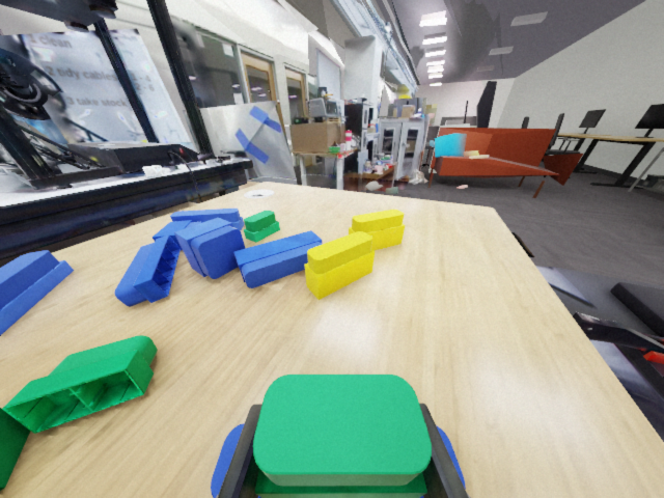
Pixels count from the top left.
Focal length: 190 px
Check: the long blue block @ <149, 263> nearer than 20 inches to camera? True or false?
True.
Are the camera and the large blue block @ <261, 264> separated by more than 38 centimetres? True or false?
False.
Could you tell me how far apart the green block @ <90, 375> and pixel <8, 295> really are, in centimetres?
21.0 centimetres.
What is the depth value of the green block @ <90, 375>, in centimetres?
14.0 centimetres.
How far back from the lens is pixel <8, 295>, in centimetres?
21.8 centimetres.
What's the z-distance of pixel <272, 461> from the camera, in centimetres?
6.1 centimetres.
